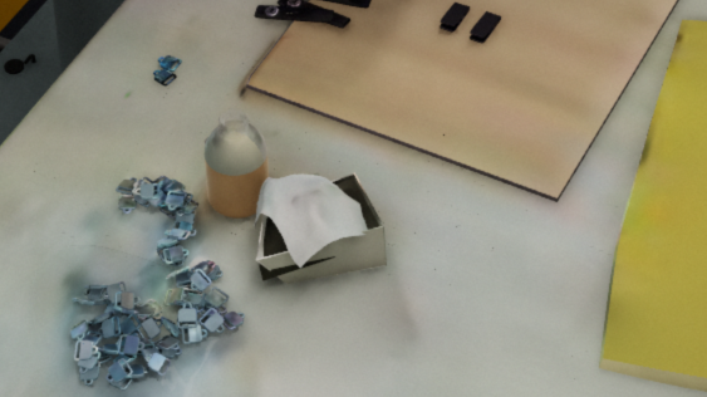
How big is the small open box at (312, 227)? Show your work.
True span ≈ 12.5 cm
Opposite edges: (260, 231), (381, 222)
Span in the image = sqrt((381 - 260)^2 + (231 - 222)^2) = 121 px
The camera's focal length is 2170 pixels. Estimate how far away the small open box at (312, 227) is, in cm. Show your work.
Depth = focal length * true span / span in the image = 2170 * 12.5 / 121 = 224.2 cm
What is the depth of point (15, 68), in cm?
303.1
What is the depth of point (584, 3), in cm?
249.4
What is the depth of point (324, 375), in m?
2.119
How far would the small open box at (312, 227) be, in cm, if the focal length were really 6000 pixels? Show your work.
Depth = focal length * true span / span in the image = 6000 * 12.5 / 121 = 619.8 cm
